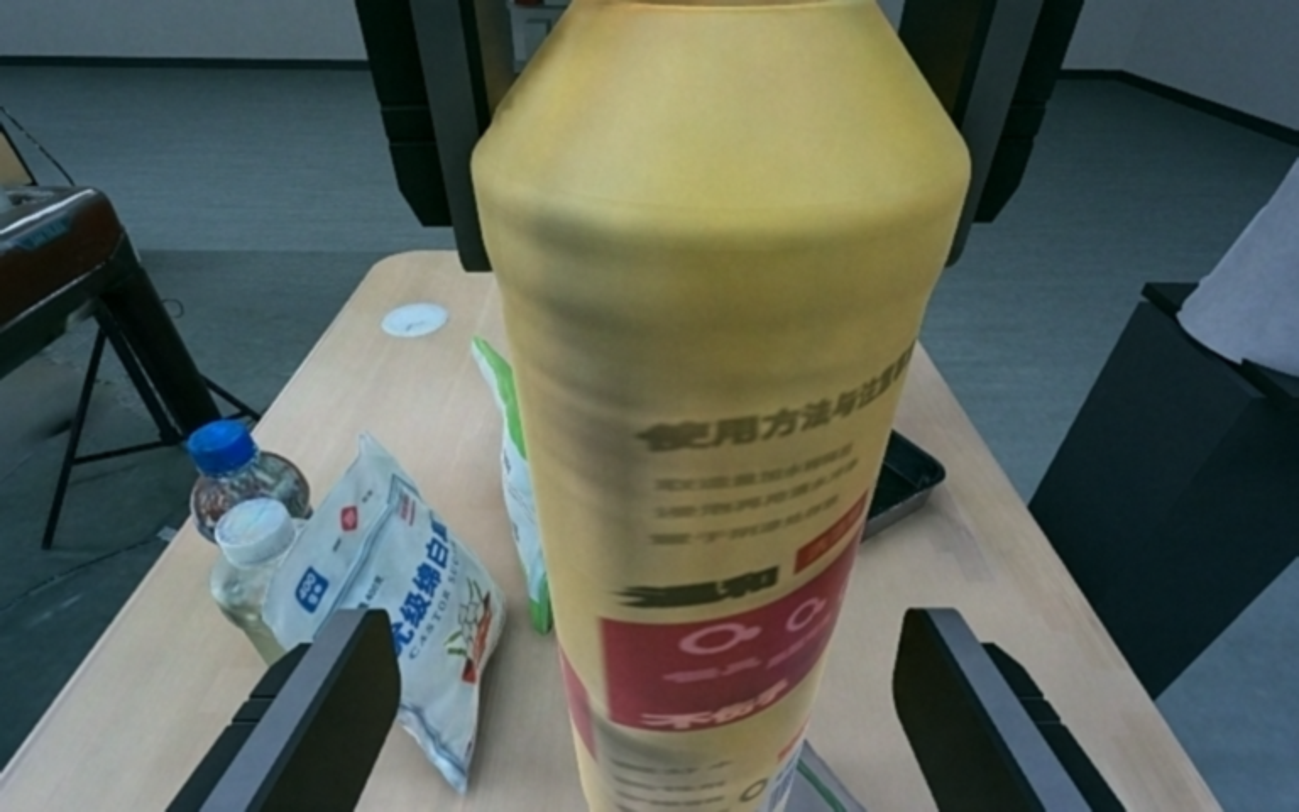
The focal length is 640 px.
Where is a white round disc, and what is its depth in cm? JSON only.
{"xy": [437, 317], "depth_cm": 77.1}
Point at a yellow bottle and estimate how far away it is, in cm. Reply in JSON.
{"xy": [662, 357], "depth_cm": 6.7}
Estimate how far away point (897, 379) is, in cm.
8.0
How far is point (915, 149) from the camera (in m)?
0.063
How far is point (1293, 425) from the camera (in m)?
0.471
